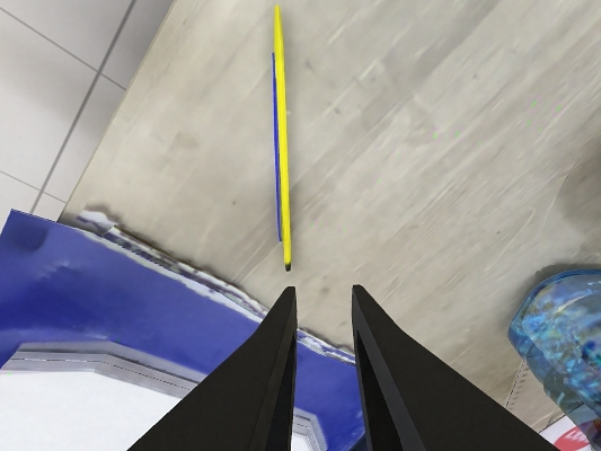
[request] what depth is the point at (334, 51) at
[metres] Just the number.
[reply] 0.151
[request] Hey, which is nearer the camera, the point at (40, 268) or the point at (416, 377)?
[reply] point at (416, 377)
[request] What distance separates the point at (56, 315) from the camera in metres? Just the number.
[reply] 0.205
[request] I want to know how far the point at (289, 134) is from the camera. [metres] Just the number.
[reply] 0.169
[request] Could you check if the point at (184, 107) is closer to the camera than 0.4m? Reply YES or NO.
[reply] YES.
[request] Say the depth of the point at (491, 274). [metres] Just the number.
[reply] 0.230
